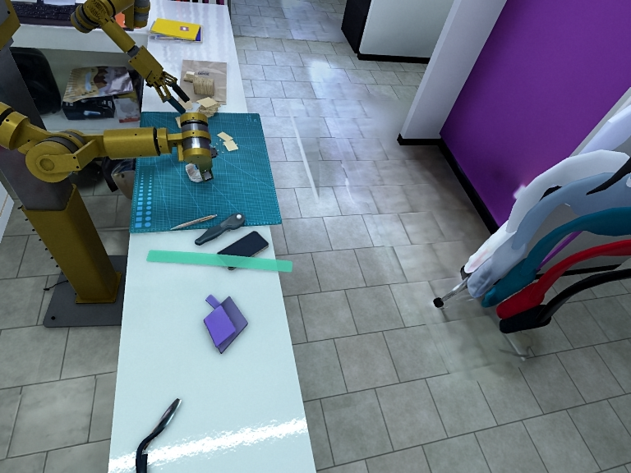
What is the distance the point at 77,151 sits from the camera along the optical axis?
2.401 ft

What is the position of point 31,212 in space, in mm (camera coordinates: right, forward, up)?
(-1106, 1452, 94)

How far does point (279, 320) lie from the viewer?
0.991 meters

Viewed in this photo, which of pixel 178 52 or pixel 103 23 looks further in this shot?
pixel 178 52

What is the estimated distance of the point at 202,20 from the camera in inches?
78.32

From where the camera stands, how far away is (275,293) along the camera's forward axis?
1.040 m

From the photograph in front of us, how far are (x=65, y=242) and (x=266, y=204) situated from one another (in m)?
1.004

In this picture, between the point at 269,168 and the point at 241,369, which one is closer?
the point at 241,369

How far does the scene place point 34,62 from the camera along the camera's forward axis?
192.1cm

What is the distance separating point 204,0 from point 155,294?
1932 millimetres

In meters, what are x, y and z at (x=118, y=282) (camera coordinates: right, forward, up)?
(-1.100, 2.083, -0.259)

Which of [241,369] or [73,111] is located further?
[73,111]

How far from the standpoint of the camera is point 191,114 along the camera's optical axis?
84.7 centimetres

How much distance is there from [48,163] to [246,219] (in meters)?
0.559

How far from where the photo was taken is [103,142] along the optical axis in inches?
32.55

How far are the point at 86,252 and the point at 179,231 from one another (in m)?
0.858

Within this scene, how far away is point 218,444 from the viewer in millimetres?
792
